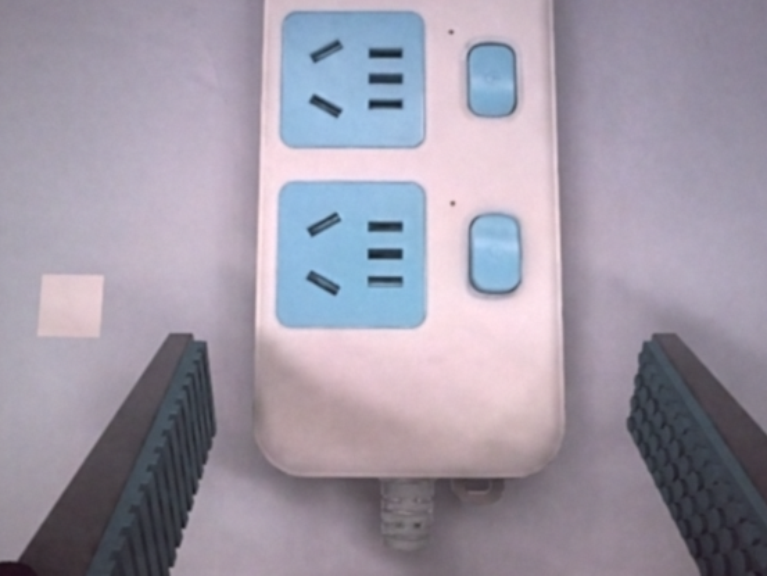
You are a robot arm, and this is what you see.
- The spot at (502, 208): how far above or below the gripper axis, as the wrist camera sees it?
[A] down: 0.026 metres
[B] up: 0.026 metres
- B
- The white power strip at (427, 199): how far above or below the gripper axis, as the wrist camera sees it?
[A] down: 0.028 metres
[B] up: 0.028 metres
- B
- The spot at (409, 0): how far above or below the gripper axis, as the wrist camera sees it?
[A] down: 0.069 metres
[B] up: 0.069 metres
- B
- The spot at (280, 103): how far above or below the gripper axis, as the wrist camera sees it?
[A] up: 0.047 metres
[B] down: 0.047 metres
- A
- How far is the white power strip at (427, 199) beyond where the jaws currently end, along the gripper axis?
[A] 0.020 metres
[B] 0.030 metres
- A
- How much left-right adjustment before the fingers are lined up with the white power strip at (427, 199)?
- right: 0.003 metres
